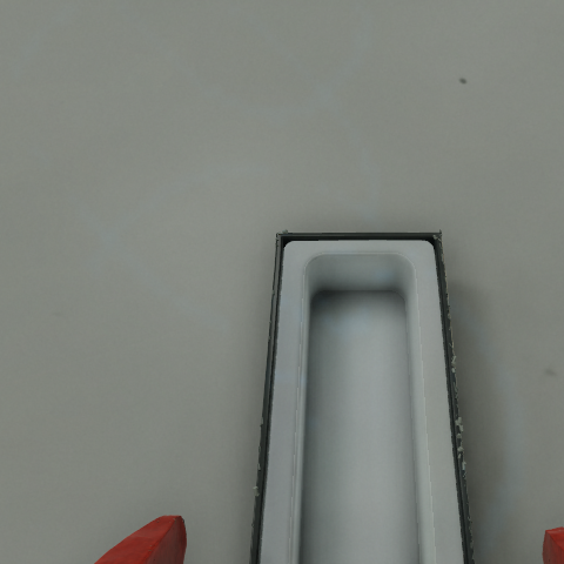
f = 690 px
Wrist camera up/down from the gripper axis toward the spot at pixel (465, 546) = down
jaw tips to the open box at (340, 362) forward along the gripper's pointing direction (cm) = 6.7
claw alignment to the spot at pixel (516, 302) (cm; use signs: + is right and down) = (+4.8, -0.4)
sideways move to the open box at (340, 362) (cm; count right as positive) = -0.5
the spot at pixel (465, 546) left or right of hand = right
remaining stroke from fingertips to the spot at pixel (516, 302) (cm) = 8.9
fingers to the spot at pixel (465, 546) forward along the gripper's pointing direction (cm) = 1.1
